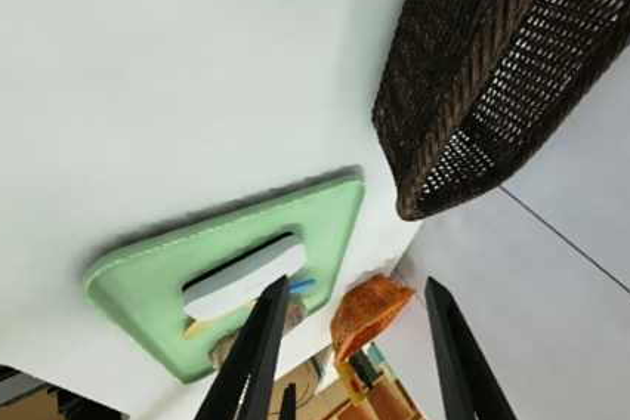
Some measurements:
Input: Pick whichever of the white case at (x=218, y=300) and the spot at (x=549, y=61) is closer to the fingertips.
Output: the white case
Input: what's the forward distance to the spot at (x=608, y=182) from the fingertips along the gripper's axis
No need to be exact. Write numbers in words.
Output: twenty-one centimetres
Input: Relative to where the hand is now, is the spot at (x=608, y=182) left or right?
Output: right
